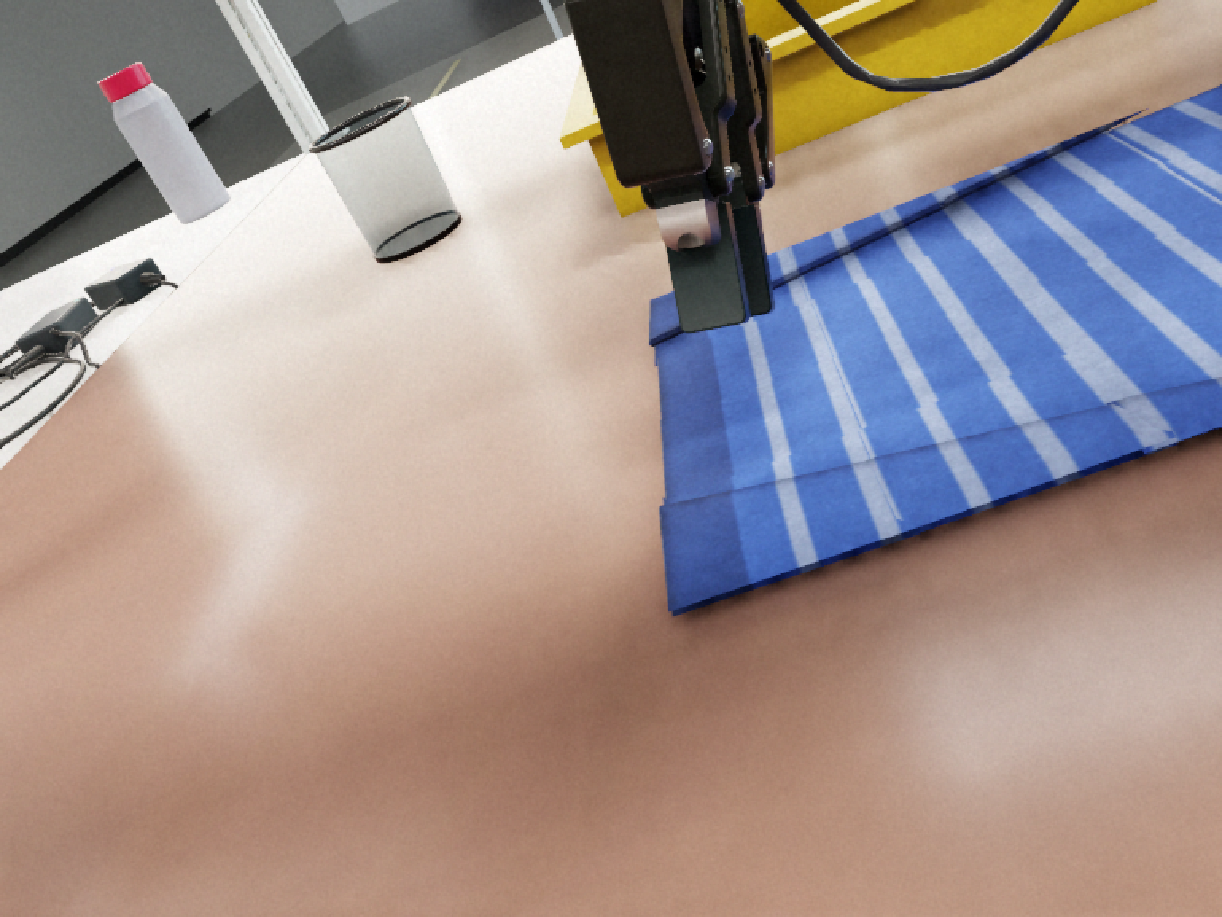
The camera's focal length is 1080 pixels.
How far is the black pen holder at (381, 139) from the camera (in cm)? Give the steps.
Physical size ≈ 7.8 cm
Edge pixels: (345, 204), (434, 160)
Apparent size = √((434 - 345)² + (204 - 160)²) = 99 px
Distance = focal length × physical size / apparent size = 1080 × 7.8 / 99 = 85.1 cm
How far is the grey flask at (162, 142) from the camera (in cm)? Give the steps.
Physical size ≈ 7.9 cm
Edge pixels: (138, 158), (188, 127)
Apparent size = √((188 - 138)² + (158 - 127)²) = 59 px
Distance = focal length × physical size / apparent size = 1080 × 7.9 / 59 = 144.6 cm
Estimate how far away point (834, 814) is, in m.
0.26
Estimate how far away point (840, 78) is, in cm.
66.9
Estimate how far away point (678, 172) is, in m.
0.31
